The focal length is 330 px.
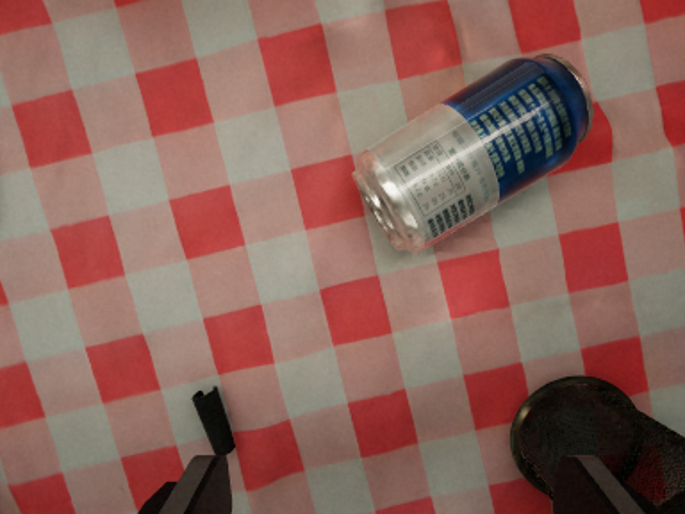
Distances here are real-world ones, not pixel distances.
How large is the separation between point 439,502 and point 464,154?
0.769 feet

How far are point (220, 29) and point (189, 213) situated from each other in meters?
0.116

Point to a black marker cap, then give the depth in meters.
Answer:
[213, 414], 0.221 meters

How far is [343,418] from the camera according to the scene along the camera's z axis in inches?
8.97

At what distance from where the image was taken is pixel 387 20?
0.203 meters

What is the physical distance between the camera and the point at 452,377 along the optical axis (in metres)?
0.222

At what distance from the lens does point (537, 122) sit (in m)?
0.147

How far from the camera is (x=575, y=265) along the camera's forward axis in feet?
0.695

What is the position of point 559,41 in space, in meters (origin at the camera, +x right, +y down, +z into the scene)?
(0.138, -0.136, 0.202)

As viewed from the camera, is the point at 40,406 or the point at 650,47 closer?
the point at 650,47

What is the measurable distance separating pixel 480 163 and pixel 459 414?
0.559 ft

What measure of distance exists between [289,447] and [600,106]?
0.995 feet

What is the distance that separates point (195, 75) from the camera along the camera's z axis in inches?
8.52

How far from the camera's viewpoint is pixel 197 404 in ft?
0.721

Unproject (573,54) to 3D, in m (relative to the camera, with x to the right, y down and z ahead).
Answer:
(0.148, -0.129, 0.202)

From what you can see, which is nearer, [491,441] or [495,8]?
[495,8]

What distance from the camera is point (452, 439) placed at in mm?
225
